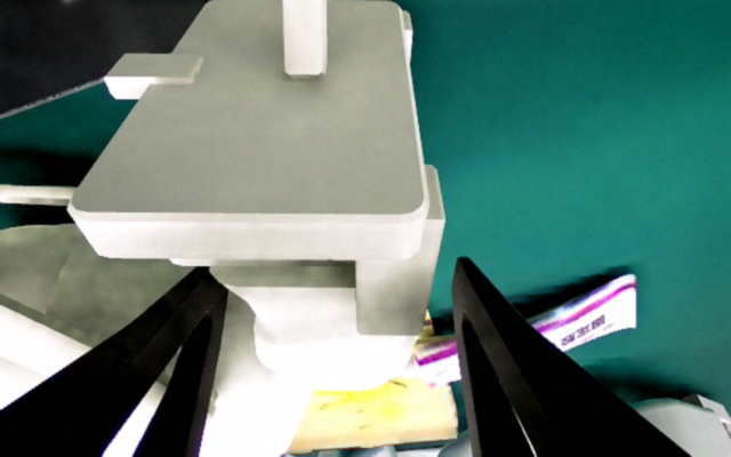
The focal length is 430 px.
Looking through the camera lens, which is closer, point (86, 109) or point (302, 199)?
point (302, 199)

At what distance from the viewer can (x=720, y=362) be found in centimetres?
29.7

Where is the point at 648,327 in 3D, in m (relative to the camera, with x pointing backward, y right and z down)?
(-0.267, 0.175, 0.061)

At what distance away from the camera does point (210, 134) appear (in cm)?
8.1

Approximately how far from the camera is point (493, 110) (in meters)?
0.16

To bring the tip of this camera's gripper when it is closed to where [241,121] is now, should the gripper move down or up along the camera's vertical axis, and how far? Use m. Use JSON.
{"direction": "up", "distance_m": 0.033}

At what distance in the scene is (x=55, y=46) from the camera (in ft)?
2.99

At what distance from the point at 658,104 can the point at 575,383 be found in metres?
0.14

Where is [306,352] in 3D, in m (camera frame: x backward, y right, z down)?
(-0.123, -0.017, 0.035)

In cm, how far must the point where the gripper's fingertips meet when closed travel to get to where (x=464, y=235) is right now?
10.3

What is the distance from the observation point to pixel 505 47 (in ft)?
0.48

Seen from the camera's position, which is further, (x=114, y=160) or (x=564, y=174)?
(x=564, y=174)

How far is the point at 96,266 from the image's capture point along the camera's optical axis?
144 mm

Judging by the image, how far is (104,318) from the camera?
0.14 metres

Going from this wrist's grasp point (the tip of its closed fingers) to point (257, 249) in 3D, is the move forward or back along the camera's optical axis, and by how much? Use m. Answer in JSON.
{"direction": "back", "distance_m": 0.053}

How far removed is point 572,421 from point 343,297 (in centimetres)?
5.1

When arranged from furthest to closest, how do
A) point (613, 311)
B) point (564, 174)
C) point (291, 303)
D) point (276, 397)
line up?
point (613, 311), point (564, 174), point (276, 397), point (291, 303)

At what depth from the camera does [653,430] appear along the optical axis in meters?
0.06

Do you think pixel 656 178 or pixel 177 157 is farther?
pixel 656 178

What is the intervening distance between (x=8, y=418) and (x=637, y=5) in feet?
0.61

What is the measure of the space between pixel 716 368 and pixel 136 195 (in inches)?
15.05

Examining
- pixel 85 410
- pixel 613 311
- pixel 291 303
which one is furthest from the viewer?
pixel 613 311

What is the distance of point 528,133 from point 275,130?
120 millimetres

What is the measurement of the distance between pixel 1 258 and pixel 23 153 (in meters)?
0.05

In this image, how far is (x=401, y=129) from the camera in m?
0.08

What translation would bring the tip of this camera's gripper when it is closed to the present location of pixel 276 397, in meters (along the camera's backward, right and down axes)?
(-0.018, -0.022, 0.043)

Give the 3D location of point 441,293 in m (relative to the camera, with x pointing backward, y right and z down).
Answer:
(-0.243, 0.043, 0.036)
